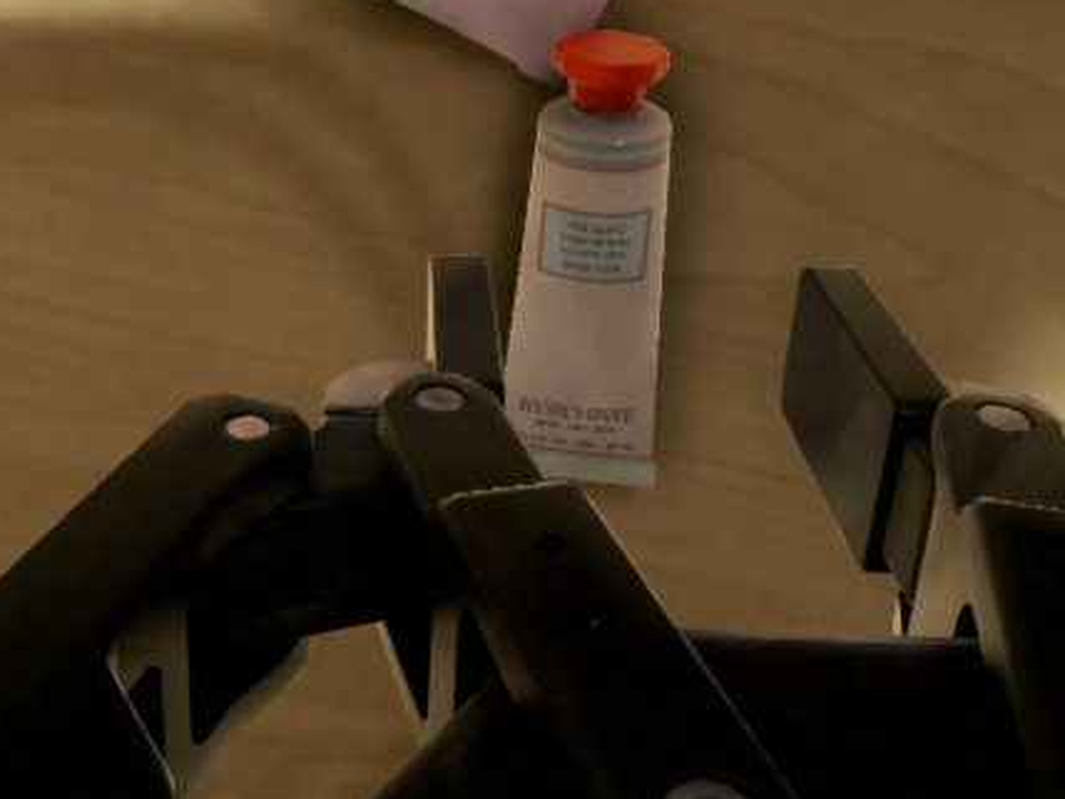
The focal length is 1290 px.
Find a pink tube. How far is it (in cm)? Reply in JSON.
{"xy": [615, 245], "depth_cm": 19.9}
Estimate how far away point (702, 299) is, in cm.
22.1
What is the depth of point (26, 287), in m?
0.223
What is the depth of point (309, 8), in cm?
20.4
